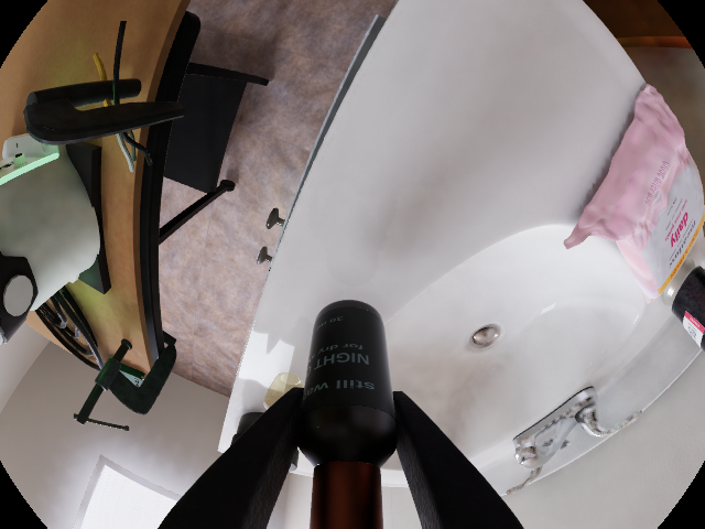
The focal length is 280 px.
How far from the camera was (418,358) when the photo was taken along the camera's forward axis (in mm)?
376

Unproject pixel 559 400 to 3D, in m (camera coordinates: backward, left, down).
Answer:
(-0.259, -0.267, 0.176)

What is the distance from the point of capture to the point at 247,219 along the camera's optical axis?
1.03 m

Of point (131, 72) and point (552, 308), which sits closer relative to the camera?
point (131, 72)

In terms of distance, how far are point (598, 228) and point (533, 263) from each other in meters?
0.15

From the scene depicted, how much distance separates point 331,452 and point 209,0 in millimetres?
1213

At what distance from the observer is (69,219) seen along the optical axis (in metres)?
0.15

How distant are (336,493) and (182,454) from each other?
1.98 meters

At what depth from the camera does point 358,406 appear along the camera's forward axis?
0.266ft

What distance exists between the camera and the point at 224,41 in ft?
2.19

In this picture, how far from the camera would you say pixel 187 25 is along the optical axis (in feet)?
0.41

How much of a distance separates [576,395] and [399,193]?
34.7 centimetres

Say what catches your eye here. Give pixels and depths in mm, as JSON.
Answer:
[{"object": "pink wipes packet", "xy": [642, 201], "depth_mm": 89}, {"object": "dark dropper bottle", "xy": [344, 333], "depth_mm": 109}]

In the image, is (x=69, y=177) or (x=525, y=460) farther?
(x=525, y=460)

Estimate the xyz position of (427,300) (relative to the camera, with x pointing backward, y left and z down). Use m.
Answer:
(-0.314, -0.088, 0.042)

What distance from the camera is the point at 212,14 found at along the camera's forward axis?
1.976 ft

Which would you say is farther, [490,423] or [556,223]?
[490,423]

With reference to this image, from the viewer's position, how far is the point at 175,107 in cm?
15.6
